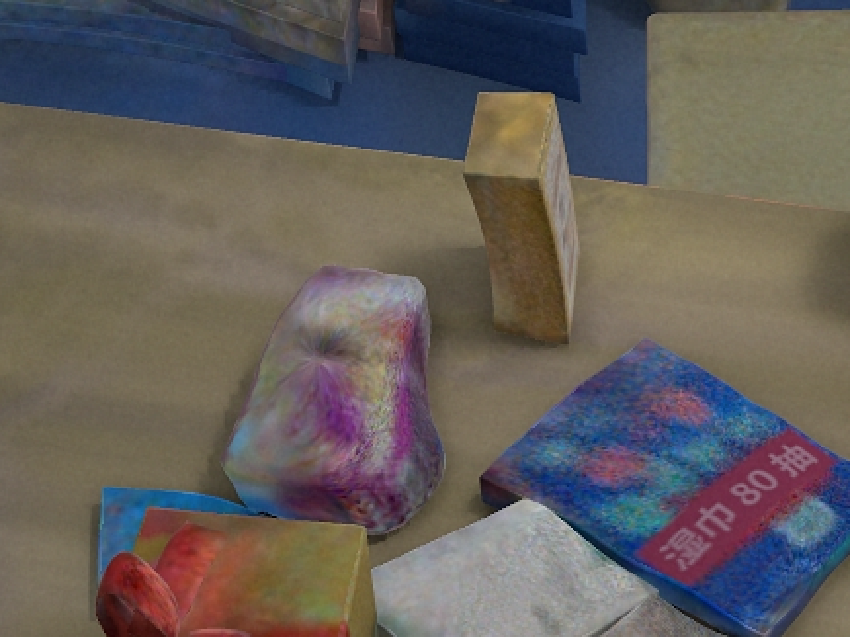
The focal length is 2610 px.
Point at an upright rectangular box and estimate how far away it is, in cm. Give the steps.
Position in the image: (520, 180)
Opposite edges: (502, 91), (543, 339)
Span in the image = √((543 - 502)² + (339 - 91)²) = 251 px
Actual span ≈ 18.2 cm
Depth = focal length · actual span / span in the image = 2610 · 18.2 / 251 = 189.3 cm
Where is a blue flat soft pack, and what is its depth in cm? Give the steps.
Position in the image: (708, 489)
Opposite edges: (549, 412), (835, 568)
Span in the image = √((835 - 549)² + (568 - 412)²) = 326 px
Actual span ≈ 23.2 cm
Depth = focal length · actual span / span in the image = 2610 · 23.2 / 326 = 185.7 cm
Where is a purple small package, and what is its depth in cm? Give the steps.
Position in the image: (317, 432)
Opposite edges: (254, 379), (431, 413)
Span in the image = √((431 - 254)² + (413 - 379)²) = 180 px
Actual span ≈ 12.7 cm
Depth = focal length · actual span / span in the image = 2610 · 12.7 / 180 = 184.2 cm
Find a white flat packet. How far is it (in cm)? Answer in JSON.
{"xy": [491, 606], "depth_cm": 169.9}
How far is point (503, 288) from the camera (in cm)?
187.4
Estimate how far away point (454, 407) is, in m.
1.867
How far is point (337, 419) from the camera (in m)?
1.780
